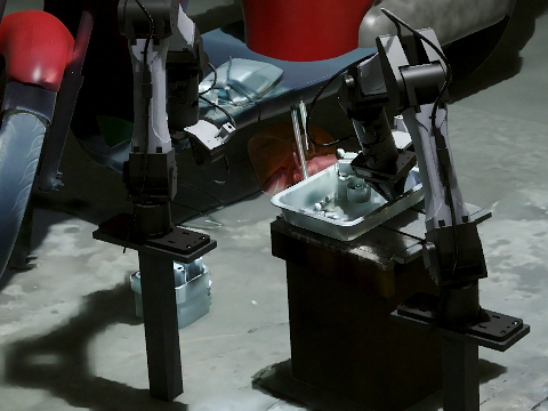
distance camera pixel <136, 6>

4.11 m

Estimate how far from the lens pixel <158, 148> is.

4.14 m

What's the camera's distance to pixel <255, 320>?

4.58 m

So how far away from us is pixel <2, 247> in this picture?

4.51 m

What is the true 3D distance from pixel <268, 395> to pixel <136, 6>?

0.73 m

please estimate depth for pixel <268, 395>

4.31 m

